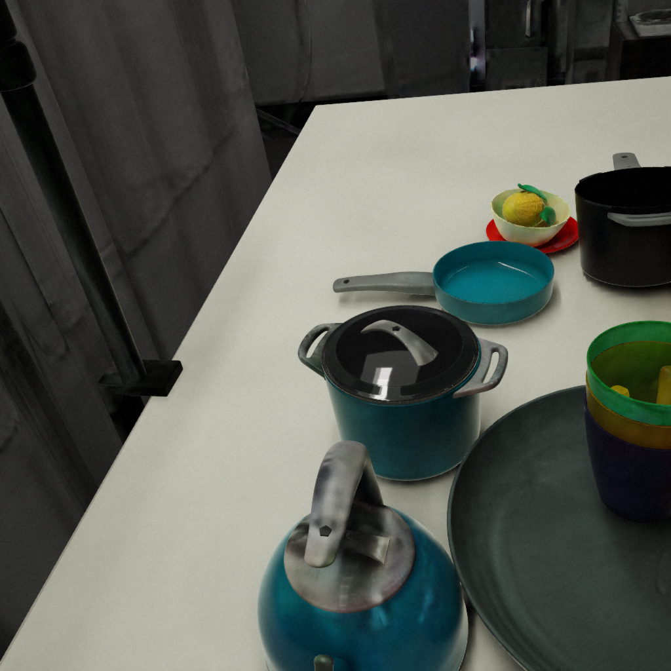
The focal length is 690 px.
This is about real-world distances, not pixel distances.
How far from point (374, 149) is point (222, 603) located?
74.0 cm

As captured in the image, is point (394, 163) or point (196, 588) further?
point (394, 163)

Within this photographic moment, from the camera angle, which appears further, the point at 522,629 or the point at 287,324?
the point at 287,324

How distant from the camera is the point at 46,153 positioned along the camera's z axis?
50.2 centimetres

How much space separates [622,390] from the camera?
426 millimetres

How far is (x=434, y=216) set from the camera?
82.4 cm

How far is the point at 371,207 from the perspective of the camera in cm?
86.7

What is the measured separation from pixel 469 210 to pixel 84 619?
59.9 cm

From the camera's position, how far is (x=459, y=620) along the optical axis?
37.8 centimetres

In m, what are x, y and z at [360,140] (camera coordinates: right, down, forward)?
(0.038, -0.298, 1.054)

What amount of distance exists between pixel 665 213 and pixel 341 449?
1.283 feet

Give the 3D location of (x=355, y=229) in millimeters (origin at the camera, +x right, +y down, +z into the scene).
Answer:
(24, -127, 825)

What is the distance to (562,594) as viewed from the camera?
1.344 ft

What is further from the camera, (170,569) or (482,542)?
(170,569)

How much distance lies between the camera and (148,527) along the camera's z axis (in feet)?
1.650

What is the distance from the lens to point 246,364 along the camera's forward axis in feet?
2.108

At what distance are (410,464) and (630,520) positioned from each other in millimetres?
145
